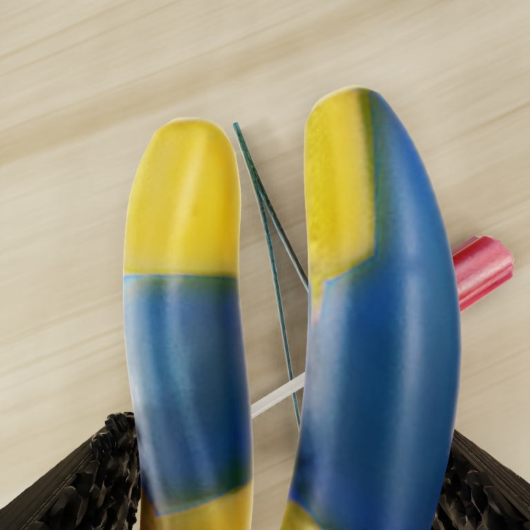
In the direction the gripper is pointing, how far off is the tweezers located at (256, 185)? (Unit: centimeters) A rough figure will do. About 5 cm.
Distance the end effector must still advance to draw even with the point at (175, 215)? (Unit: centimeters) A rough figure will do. About 1 cm.
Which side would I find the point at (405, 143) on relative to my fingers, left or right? Right.
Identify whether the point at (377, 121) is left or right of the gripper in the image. Right.
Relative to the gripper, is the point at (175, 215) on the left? Yes.
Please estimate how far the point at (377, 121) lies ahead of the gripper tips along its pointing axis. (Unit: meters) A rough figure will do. About 0.01 m.
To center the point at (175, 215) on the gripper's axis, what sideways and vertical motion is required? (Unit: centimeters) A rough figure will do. 2 cm left, 5 cm up.
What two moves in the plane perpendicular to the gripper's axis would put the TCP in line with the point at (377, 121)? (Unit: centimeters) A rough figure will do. 2 cm right, 7 cm up.
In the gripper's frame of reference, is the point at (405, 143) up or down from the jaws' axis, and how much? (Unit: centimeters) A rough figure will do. 6 cm up.
